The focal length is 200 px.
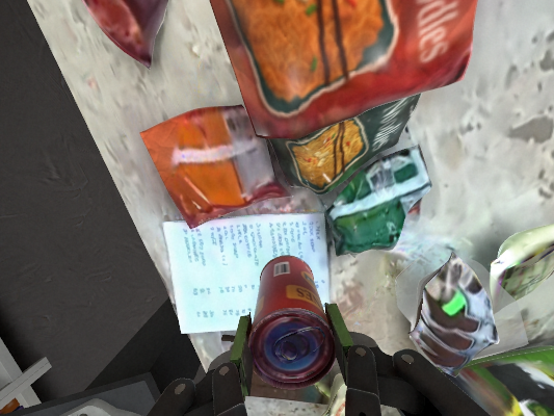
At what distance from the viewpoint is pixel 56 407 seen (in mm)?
275

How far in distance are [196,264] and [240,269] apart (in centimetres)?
5.6

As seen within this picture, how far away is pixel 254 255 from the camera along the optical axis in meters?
0.261

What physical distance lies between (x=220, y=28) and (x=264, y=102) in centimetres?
5.2

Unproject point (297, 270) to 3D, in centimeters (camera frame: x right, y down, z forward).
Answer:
(1.8, 5.4, 17.3)

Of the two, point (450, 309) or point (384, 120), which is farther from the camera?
point (450, 309)

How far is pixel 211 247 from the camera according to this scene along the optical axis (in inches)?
10.24

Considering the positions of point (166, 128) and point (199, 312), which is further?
point (199, 312)

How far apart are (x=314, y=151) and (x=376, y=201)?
94 mm

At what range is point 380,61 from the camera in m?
0.124

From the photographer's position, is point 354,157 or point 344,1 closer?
point 344,1

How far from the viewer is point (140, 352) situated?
405mm

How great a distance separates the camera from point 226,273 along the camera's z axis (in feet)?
0.867

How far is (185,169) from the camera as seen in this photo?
22.8 cm

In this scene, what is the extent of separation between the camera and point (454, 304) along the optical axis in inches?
8.23

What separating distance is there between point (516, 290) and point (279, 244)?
0.274 m

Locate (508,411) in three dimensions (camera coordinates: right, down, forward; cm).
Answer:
(24.6, 21.6, 21.4)
